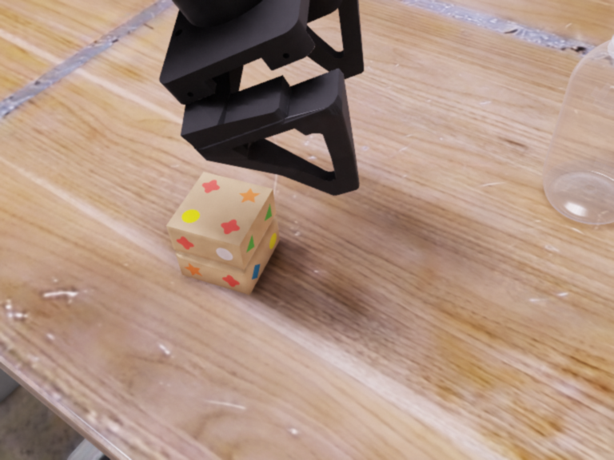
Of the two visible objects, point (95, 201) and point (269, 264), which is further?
point (95, 201)

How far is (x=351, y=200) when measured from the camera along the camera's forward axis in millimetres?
458

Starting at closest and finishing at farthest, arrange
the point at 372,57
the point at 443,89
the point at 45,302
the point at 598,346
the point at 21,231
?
the point at 598,346 < the point at 45,302 < the point at 21,231 < the point at 443,89 < the point at 372,57

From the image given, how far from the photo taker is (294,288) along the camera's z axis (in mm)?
411

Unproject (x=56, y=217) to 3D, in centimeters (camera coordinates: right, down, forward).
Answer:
(-17.4, -0.9, 46.4)

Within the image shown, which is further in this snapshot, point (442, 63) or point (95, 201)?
point (442, 63)

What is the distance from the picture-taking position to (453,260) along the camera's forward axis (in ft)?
1.372

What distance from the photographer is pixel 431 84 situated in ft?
1.761

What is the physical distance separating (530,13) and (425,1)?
9.4 centimetres

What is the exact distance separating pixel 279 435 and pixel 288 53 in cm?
20.0

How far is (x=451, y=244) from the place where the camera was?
0.427 meters

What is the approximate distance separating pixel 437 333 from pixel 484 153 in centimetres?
15.8

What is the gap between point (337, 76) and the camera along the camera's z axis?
258mm

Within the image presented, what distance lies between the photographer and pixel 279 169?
0.302m

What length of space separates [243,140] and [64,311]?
0.206 metres

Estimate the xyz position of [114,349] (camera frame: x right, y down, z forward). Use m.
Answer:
(-0.112, 0.070, 0.390)

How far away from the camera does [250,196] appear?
15.66 inches
